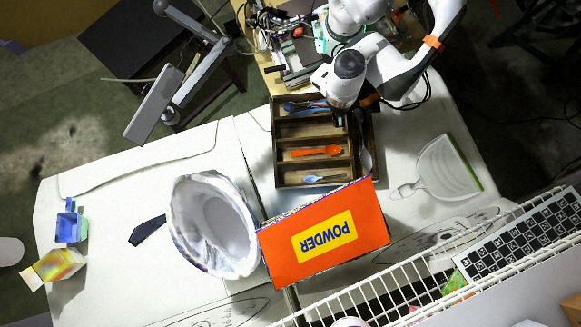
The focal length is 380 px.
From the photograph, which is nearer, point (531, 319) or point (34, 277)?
point (531, 319)

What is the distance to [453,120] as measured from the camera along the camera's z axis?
1.200m

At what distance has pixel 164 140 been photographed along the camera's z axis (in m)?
1.291

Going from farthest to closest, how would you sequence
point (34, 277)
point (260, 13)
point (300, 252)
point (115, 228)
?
1. point (260, 13)
2. point (115, 228)
3. point (34, 277)
4. point (300, 252)

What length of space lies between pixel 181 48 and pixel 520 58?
2.007 m

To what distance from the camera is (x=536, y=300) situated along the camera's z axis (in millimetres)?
446

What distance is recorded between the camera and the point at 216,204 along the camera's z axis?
1140 millimetres

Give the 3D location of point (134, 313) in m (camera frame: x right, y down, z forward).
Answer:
(-0.454, 0.438, 1.112)

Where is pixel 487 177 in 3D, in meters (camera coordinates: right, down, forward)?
(0.600, 0.043, 1.160)

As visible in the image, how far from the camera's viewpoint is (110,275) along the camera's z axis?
113.5cm

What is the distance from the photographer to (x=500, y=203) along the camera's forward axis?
1099 millimetres

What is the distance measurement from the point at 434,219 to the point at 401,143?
9.74 inches

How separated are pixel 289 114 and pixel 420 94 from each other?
0.427 meters

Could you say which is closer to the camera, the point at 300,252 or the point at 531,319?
the point at 531,319

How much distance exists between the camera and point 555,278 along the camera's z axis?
450 mm

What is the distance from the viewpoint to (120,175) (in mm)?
1216

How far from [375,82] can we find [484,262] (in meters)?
0.456
